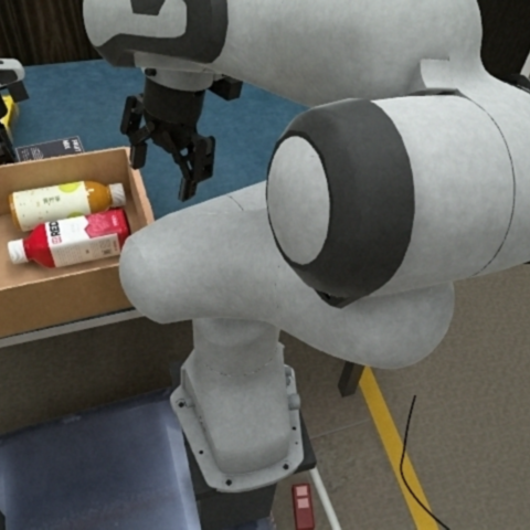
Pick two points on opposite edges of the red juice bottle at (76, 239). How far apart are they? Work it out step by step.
Actual span ≈ 17.0 cm
Edges: (24, 250), (131, 229)
Span in pixels = √((131 - 24)² + (250 - 229)²) = 109 px
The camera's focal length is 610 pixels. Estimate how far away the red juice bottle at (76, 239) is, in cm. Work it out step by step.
Depth = focal length · actual span / span in pixels = 610 · 17.0 / 109 = 95.1 cm
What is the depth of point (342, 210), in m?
0.286
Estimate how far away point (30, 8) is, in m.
1.411
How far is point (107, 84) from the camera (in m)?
1.347
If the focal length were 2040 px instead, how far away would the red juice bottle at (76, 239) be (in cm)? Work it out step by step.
Depth = focal length · actual span / span in pixels = 2040 · 17.0 / 109 = 318.2 cm
